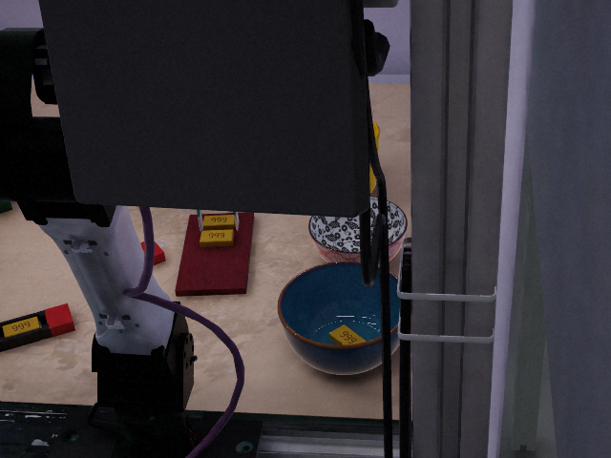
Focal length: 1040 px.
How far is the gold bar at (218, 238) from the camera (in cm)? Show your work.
Actual size ≈ 4.0 cm
Edge pixels: (200, 238), (232, 238)
Apparent size = 232 - 200 = 32 px
Depth = focal length · actual size / apparent size = 1040 · 4.0 / 32 = 130.0 cm
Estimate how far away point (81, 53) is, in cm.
47.9
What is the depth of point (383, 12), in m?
1.591
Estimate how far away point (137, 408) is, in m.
0.960
